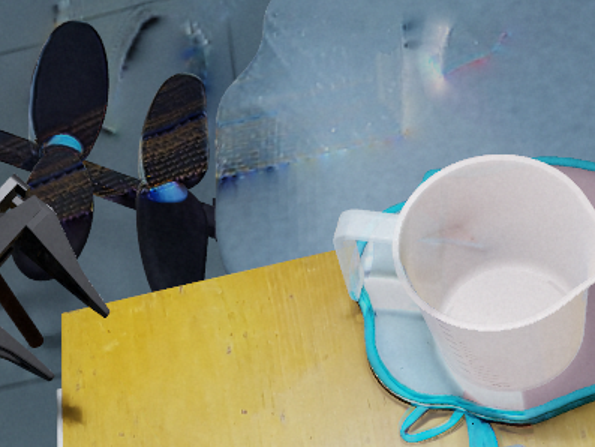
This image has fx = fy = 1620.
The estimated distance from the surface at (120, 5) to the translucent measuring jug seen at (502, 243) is 154 cm.
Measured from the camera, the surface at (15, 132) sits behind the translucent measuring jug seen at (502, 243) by 134 cm.
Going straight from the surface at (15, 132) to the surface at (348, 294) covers 138 cm.
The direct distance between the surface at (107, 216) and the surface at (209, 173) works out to 16 cm.
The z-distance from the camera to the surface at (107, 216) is 233 cm.
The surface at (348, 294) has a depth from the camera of 116 cm.
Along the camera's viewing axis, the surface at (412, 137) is 173 cm out.
